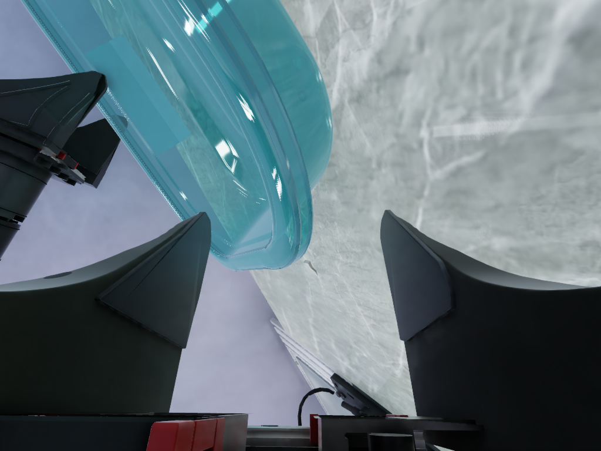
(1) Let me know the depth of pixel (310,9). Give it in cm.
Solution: 15.2 cm.
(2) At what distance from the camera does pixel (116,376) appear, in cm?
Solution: 8.4 cm.
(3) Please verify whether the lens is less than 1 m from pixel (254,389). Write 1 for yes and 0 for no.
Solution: 1
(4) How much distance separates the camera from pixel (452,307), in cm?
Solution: 8.2 cm.
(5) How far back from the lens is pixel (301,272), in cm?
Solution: 36.4 cm.
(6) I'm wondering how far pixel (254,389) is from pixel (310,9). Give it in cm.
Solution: 70.1 cm.
